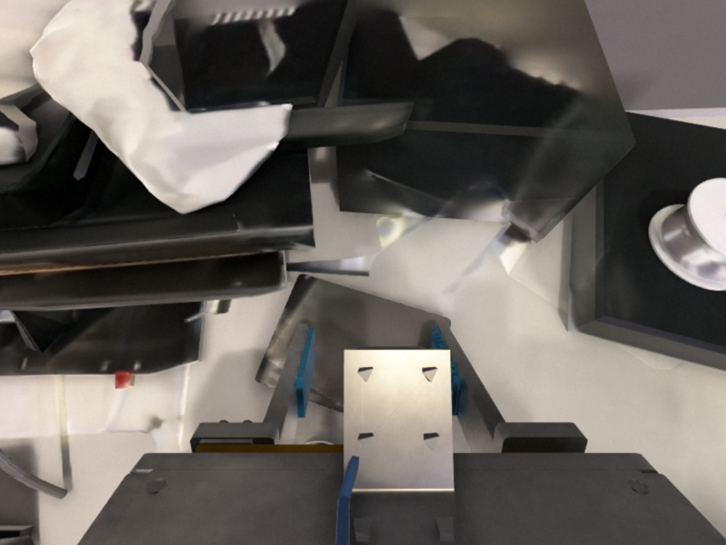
viewer distance to the spot at (551,445)	4.3 in.
farther object (the white solder wire roll at (710,227) | the spot at (517,512))	The white solder wire roll at (710,227).
the spot at (652,259) distance from the black slotted panel at (302,46)	9.2 in.
